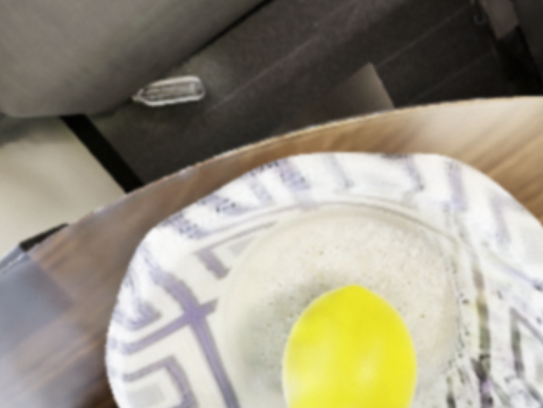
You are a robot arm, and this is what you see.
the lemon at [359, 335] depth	4 in.
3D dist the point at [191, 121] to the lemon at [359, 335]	48 in.
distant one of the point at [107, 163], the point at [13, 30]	The point at [107, 163].
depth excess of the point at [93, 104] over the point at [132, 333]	38 in.
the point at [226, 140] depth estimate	49 in.
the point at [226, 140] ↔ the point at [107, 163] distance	20 in.
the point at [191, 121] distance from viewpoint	49 in.
